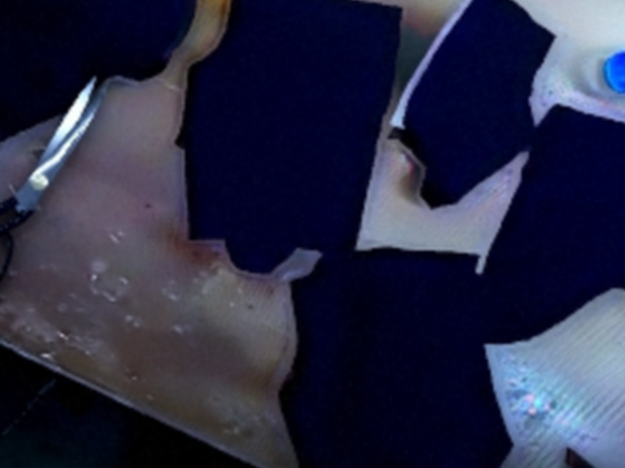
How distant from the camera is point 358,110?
107.0cm

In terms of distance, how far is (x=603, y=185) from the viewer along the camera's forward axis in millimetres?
1110

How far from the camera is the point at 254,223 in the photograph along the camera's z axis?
105.0 centimetres

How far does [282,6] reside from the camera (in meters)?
1.061

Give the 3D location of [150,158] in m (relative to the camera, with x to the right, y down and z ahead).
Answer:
(-0.186, -0.088, 1.038)

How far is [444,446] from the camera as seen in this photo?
3.519ft

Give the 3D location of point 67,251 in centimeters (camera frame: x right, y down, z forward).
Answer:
(-27.6, 1.8, 102.2)

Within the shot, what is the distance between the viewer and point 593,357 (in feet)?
3.624

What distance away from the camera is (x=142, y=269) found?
3.391 ft

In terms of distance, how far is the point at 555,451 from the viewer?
1.095m

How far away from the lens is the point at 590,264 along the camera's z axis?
1.104 meters
